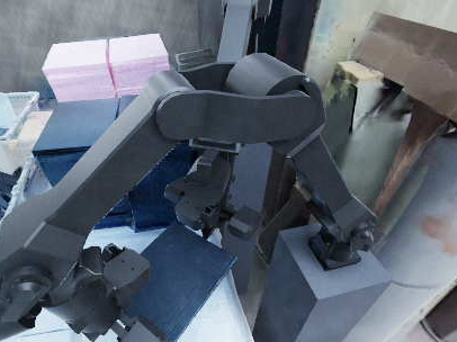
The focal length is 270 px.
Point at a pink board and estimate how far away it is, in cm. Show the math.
Location: (150, 45)
Edge pixels: (109, 52), (163, 45)
Size in pixels = sqrt((163 - 109)**2 + (52 - 45)**2) = 54 px
Real size ~ 15.7 cm
Distance = focal length * real size / size in pixels = 270 * 15.7 / 54 = 78.5 cm
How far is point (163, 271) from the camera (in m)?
0.496
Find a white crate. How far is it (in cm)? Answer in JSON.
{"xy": [11, 114], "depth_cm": 111.6}
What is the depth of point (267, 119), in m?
0.197
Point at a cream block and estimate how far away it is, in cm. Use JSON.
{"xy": [351, 72], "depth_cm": 73.8}
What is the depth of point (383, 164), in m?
0.819
